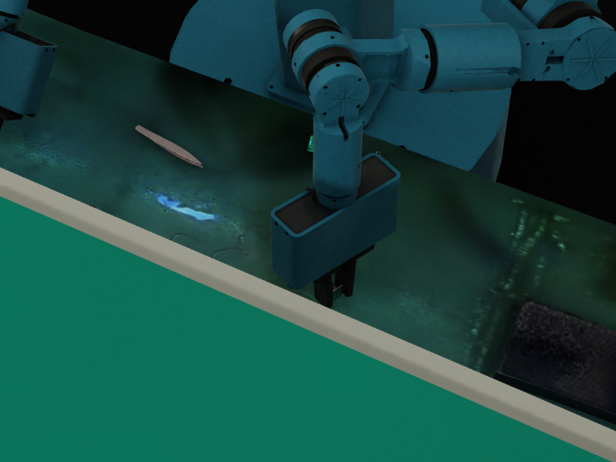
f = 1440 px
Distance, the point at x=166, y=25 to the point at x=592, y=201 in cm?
Roughly 87 cm.

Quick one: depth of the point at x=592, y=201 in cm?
Roughly 252 cm.

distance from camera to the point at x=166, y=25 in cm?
Roughly 274 cm.

